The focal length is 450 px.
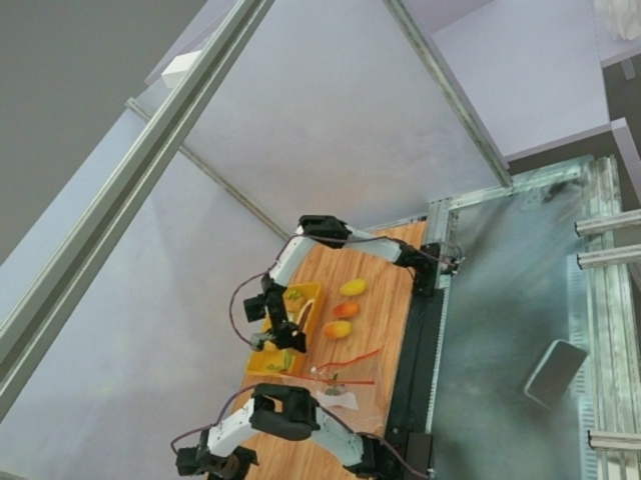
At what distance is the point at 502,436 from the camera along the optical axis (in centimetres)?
103.8

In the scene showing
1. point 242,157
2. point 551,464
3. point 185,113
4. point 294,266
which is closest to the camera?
point 185,113

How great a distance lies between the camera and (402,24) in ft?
3.727

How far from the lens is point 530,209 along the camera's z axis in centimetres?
137.3

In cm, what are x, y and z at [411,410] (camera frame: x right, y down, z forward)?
(24.7, 46.6, 122.4)

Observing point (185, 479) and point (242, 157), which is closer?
point (185, 479)

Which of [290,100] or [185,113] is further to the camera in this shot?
[290,100]

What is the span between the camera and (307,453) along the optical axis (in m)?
1.364

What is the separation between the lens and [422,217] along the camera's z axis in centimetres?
169.4

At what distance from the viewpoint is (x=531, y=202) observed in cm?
138.7

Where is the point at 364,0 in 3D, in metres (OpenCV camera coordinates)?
(0.111, -0.609, 1.141)

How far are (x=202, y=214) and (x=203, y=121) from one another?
1.228 feet

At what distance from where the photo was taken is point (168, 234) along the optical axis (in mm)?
1696

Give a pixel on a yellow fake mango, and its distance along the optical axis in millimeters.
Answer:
(354, 287), 1605 millimeters

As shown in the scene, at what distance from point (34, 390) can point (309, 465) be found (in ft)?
2.707

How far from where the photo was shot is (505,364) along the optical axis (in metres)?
1.135

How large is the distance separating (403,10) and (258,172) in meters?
0.897

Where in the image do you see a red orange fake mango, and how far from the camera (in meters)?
(351, 310), 1.558 meters

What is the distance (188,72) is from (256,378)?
1348mm
